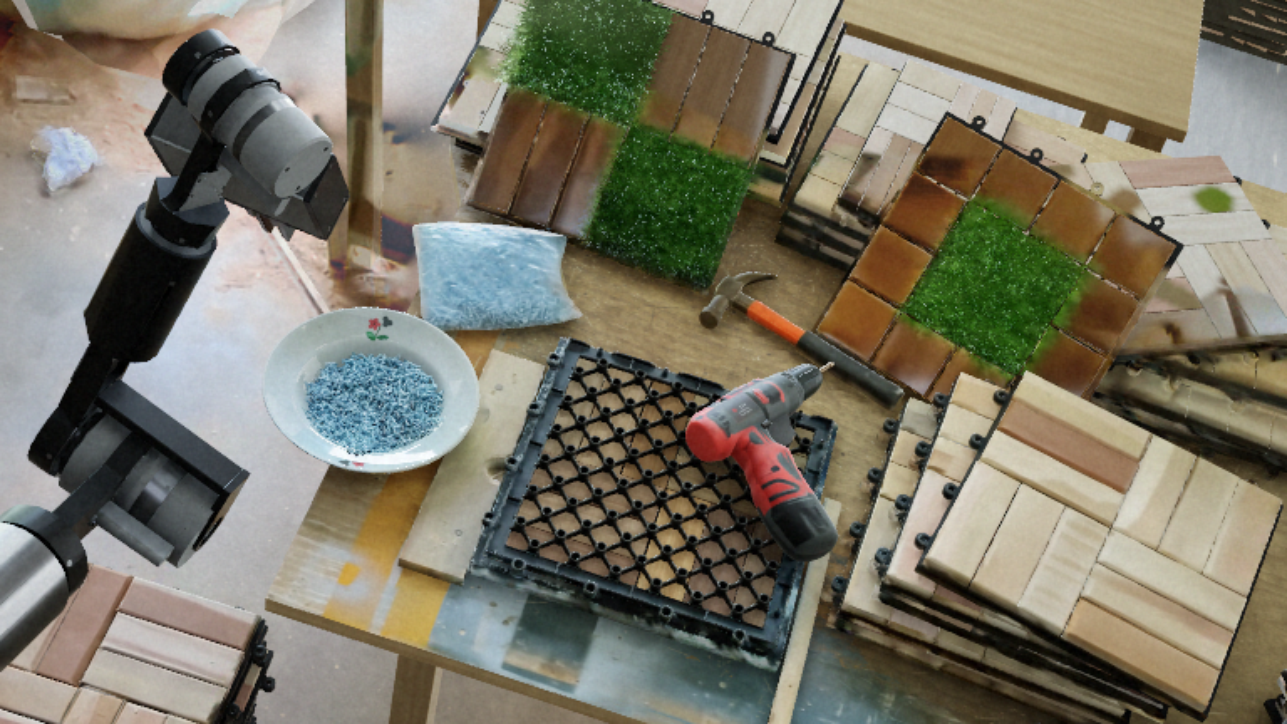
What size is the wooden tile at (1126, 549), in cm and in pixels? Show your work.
Actual span ≈ 29.2 cm
Endpoints: (968, 466), (1244, 611)
Span in pixels = √((1244 − 968)² + (611 − 466)²) = 312 px
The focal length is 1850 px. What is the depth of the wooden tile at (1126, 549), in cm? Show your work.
Depth = focal length × actual span / span in pixels = 1850 × 29.2 / 312 = 173.1 cm
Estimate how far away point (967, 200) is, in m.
2.113
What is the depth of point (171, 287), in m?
1.336
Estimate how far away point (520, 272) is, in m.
2.016
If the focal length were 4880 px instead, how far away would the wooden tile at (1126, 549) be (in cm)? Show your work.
Depth = focal length × actual span / span in pixels = 4880 × 29.2 / 312 = 456.7 cm
